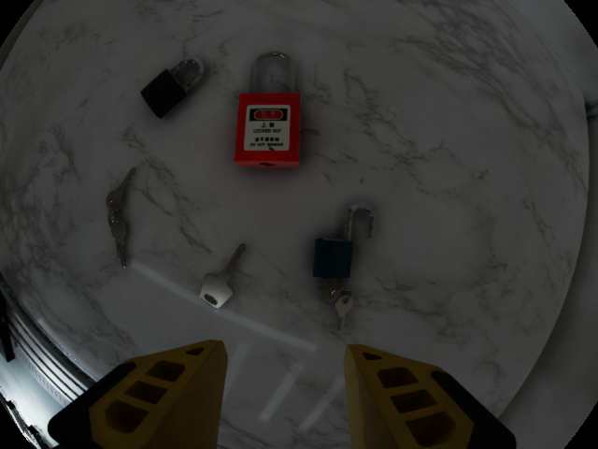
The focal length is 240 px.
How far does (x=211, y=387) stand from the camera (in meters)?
0.07

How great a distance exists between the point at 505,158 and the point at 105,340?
0.42 meters

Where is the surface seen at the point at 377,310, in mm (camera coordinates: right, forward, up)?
(59, 163, -63)

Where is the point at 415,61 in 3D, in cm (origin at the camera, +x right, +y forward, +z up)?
(9.9, 15.3, 13.8)

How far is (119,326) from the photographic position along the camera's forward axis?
158 millimetres

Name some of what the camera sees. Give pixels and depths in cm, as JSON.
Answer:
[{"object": "red padlock", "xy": [267, 114], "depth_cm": 13.2}, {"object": "black padlock", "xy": [164, 94], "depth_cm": 13.7}, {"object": "small blue padlock", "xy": [330, 264], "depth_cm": 14.8}, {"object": "keys", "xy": [119, 192], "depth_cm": 14.8}, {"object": "key", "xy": [221, 290], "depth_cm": 15.6}]

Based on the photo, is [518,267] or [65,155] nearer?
[65,155]

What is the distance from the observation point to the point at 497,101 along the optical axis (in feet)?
0.52

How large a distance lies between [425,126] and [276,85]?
117 millimetres

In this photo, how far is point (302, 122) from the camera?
15.4 cm

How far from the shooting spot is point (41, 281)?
0.15m

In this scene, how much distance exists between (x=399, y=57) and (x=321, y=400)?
0.30 meters

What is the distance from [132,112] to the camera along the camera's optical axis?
0.15m

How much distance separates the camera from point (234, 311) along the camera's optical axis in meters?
0.16

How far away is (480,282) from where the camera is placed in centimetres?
16.6

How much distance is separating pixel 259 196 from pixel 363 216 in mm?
72
